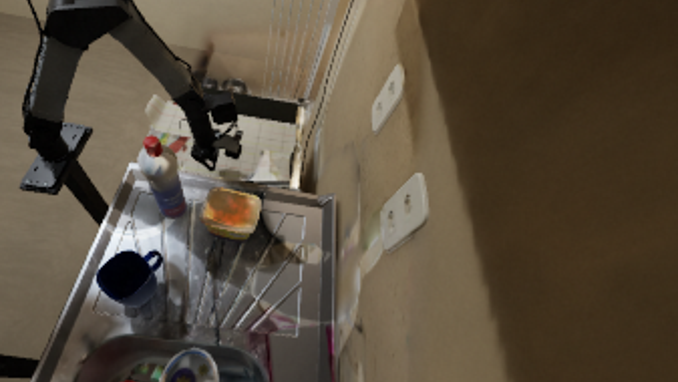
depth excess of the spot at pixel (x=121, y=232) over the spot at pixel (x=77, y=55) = 124 mm
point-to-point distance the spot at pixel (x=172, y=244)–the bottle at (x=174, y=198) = 115 mm
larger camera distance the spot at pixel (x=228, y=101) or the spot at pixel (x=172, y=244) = The spot at pixel (x=228, y=101)
